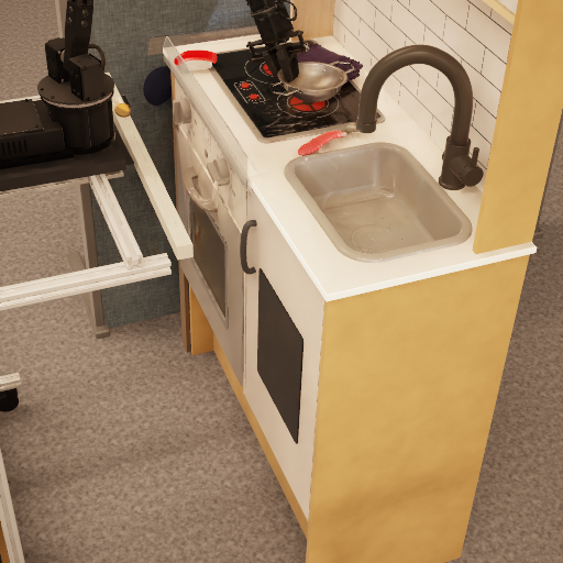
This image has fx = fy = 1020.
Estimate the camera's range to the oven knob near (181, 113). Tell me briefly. Its depth is about 1.59 m.
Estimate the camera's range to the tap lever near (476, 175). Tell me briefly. Its depth is about 1.30 m.
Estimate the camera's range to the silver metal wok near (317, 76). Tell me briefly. Its depth is about 1.50 m.
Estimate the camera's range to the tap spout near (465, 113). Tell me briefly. Its depth is about 1.27 m.
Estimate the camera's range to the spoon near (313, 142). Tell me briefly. Its depth is about 1.40 m.
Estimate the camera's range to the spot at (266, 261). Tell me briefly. Its depth is about 1.38 m.
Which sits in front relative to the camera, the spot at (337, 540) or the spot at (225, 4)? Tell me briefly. The spot at (337, 540), I think.
